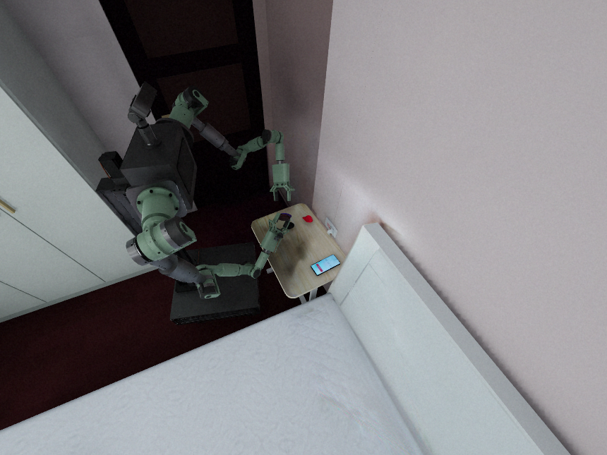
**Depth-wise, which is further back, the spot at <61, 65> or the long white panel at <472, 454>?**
the spot at <61, 65>

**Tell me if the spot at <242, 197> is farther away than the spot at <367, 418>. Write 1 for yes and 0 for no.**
1

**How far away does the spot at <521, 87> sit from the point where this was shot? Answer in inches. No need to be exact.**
21 inches

